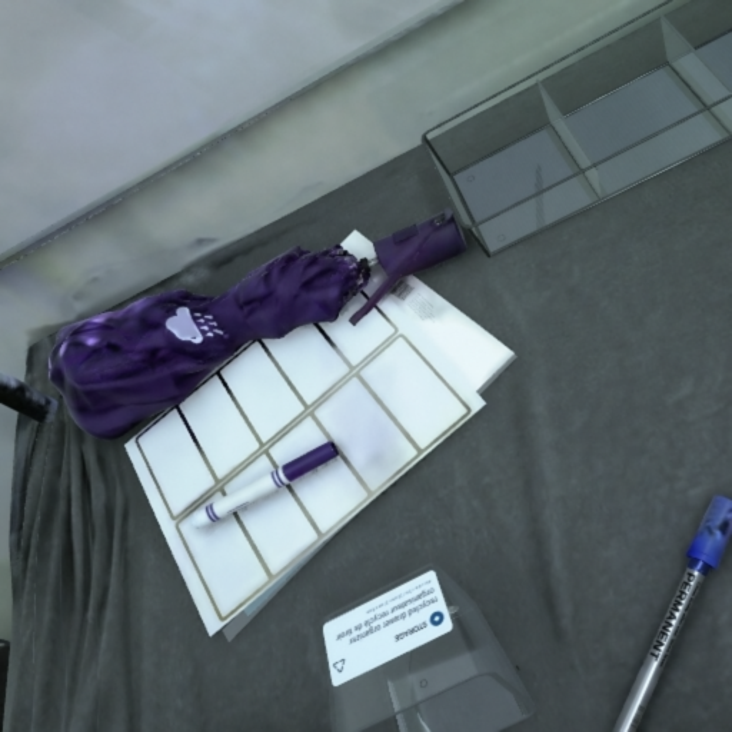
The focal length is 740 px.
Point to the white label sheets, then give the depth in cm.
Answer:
[322,379], 64.7 cm

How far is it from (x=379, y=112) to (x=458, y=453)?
1.113 ft

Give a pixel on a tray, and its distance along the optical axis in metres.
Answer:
[528, 172], 0.664 metres

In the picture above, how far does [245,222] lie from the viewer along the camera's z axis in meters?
0.77

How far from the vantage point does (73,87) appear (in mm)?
607

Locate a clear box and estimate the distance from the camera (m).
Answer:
(416, 671), 0.408 m

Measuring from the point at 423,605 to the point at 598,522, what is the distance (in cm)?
14.5

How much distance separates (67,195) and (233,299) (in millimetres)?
182

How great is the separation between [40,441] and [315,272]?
0.34 metres

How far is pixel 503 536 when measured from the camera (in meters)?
0.52

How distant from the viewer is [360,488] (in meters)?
0.58

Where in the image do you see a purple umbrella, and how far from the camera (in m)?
[298, 289], 0.649 m

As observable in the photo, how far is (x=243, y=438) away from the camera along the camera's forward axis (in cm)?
65.2

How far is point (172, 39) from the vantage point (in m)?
0.59

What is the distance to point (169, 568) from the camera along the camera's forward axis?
0.62 metres

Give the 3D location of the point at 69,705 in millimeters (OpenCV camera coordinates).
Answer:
(-235, 269, 589)

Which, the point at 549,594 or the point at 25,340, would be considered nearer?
the point at 549,594

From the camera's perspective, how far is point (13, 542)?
71.6 cm

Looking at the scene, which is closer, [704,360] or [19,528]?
[704,360]

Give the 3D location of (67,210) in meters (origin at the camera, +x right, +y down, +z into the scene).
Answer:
(-0.280, -0.146, 0.699)

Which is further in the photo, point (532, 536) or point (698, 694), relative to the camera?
point (532, 536)
